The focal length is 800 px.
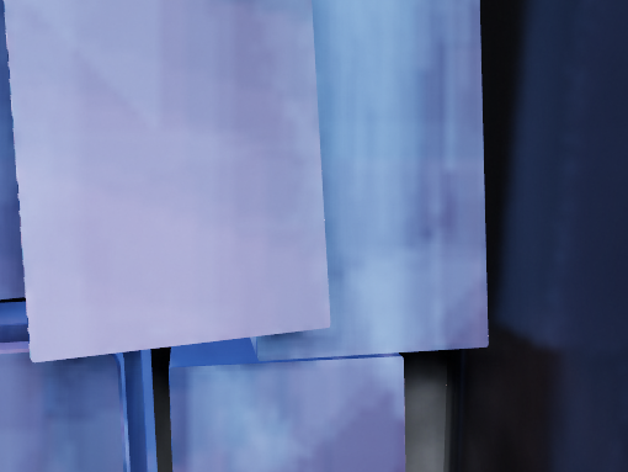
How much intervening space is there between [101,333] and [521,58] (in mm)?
68

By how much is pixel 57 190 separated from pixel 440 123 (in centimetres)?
5.2

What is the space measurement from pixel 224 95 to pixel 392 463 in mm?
57

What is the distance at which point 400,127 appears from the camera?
0.10m

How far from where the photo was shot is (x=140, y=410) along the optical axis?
0.355ft

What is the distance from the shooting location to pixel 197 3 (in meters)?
0.08

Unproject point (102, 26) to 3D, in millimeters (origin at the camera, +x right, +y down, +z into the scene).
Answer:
(-21, -21, 76)

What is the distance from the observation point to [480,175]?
10.7 centimetres

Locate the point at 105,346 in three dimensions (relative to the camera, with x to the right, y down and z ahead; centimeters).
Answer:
(-2.1, 1.1, 7.8)

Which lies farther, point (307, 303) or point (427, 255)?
point (427, 255)

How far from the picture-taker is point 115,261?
78 millimetres

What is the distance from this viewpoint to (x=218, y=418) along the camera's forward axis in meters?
0.10

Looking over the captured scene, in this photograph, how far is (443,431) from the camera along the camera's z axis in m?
0.14

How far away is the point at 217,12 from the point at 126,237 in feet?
0.08

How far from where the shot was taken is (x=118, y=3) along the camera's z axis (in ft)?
0.25

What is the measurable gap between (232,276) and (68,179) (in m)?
0.02

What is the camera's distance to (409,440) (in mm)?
135

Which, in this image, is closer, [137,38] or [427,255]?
[137,38]

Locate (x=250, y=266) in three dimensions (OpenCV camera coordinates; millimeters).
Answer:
(-7, 3, 83)
